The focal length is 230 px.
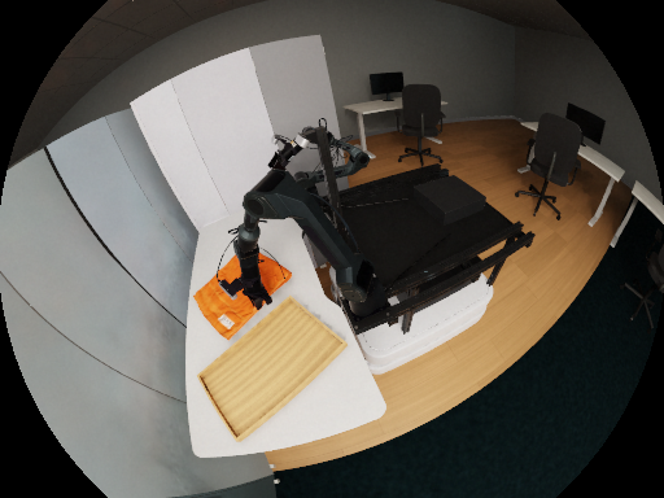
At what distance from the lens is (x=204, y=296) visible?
83.0 cm

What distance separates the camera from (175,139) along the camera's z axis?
0.880 metres

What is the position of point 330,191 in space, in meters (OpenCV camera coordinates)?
(-0.006, -0.186, 0.727)

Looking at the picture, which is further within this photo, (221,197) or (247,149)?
(221,197)

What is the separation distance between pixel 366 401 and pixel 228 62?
4.631ft

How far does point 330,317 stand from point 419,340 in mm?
536

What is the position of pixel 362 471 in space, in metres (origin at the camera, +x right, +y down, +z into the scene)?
(0.158, 1.150, 0.789)

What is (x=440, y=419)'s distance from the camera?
0.909 metres

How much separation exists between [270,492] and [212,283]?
1.138 metres

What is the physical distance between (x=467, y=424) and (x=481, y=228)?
1044mm

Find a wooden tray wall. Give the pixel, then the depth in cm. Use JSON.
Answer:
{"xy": [341, 348], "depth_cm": 59.6}

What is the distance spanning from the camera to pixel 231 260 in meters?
0.949

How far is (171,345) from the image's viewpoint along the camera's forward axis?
76.1cm

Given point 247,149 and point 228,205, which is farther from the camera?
point 228,205

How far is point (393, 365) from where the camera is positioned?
1.064 m

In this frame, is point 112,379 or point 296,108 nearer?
point 112,379

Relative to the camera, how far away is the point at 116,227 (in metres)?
0.626

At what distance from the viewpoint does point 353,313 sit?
24.18 inches
